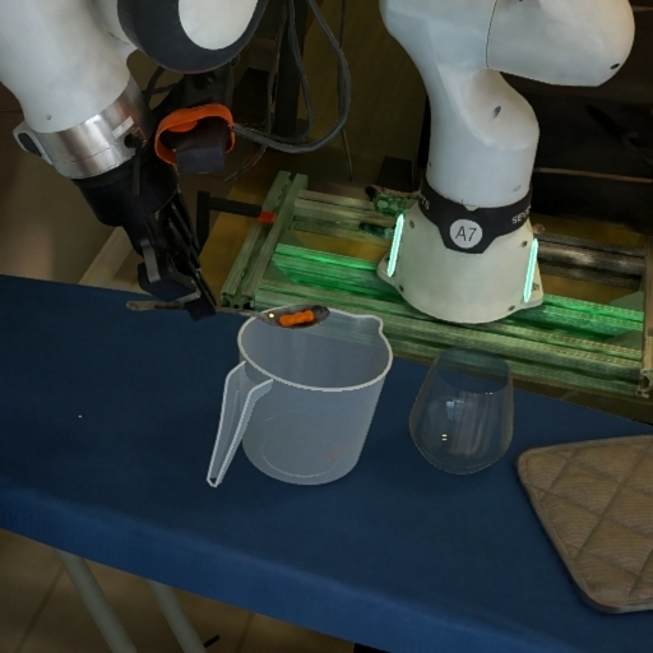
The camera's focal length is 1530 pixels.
Of the pair the spot at pixel (350, 171) and the silver spoon @ (274, 319), the one farther out is the spot at pixel (350, 171).
In the depth comparison of the clear glass @ (473, 424) and the spot at pixel (56, 574), the closer one is the clear glass @ (473, 424).
Comparing the spot at pixel (519, 288) with the spot at pixel (432, 481), the object at greater depth is the spot at pixel (519, 288).
In this image, the depth of the translucent measuring cup @ (315, 413) is roughly 129cm.
Of the spot at pixel (292, 207) and the spot at pixel (563, 476), the one nearer the lens is the spot at pixel (563, 476).
The distance between the lens and the spot at pixel (216, 537) is 129cm.
The estimated distance from the silver spoon @ (274, 319) to the translucent measuring cup @ (315, 413) is 9cm.
